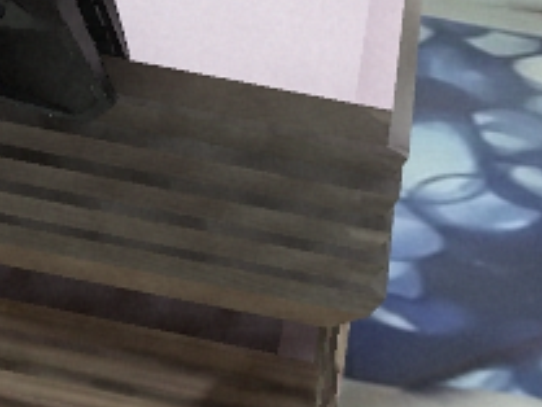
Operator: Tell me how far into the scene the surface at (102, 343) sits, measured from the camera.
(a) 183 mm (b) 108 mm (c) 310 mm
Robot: c
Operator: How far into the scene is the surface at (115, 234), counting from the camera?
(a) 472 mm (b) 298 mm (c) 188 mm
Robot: b
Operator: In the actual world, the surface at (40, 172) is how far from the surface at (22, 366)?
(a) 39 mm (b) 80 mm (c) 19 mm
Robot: a
